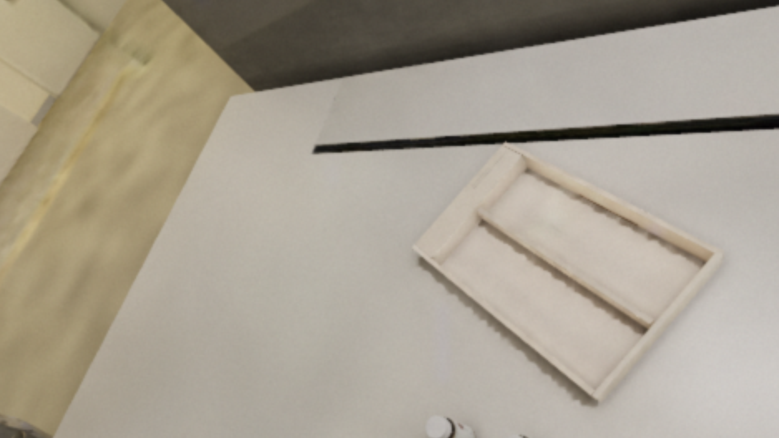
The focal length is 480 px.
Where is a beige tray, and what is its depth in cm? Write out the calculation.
Pixel: (577, 249)
Endpoints: (508, 326), (616, 196)
Apparent size = sqrt((616 - 508)^2 + (326 - 196)^2) = 169 px
Actual size ≈ 18.2 cm
Distance = focal length * actual size / apparent size = 480 * 18.2 / 169 = 51.7 cm
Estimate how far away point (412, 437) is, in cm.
53.4
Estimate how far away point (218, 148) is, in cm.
100.9
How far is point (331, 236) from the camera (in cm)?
73.3
